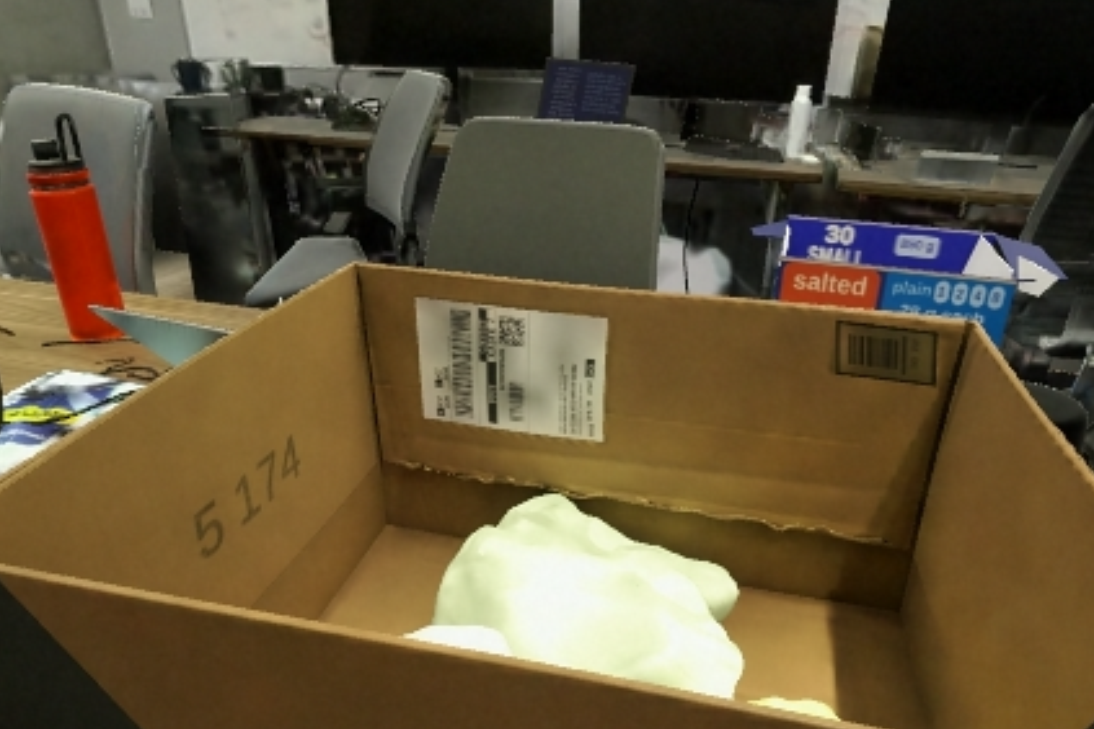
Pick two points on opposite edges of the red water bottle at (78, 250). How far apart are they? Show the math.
Real span ≈ 27.8 cm
Edges: (47, 139), (104, 338)
Span in pixels = √((104 − 47)² + (338 − 139)²) = 207 px
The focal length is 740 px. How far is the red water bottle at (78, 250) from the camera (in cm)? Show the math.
Depth = focal length × real span / span in pixels = 740 × 27.8 / 207 = 99.4 cm
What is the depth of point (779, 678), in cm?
53.4
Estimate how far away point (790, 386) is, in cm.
53.2
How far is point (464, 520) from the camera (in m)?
0.657
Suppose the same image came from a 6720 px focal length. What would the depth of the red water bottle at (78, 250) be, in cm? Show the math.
Depth = focal length × real span / span in pixels = 6720 × 27.8 / 207 = 902.5 cm
